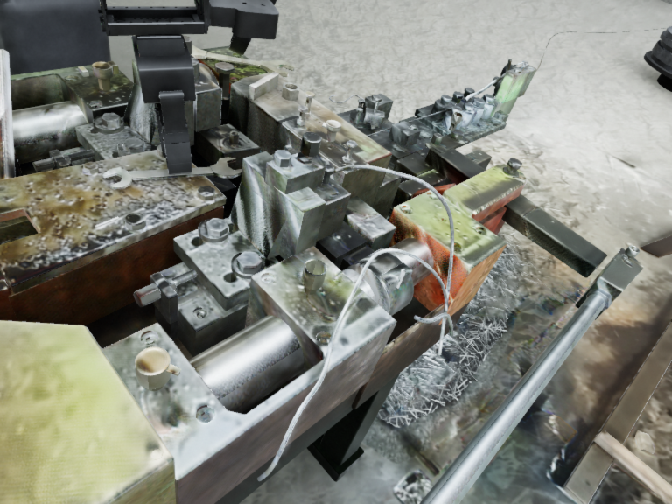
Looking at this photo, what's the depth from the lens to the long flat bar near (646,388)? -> 153.5 centimeters
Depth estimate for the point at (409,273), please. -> 56.8 centimeters
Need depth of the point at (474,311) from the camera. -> 161.3 centimeters
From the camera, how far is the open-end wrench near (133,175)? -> 58.6 centimeters
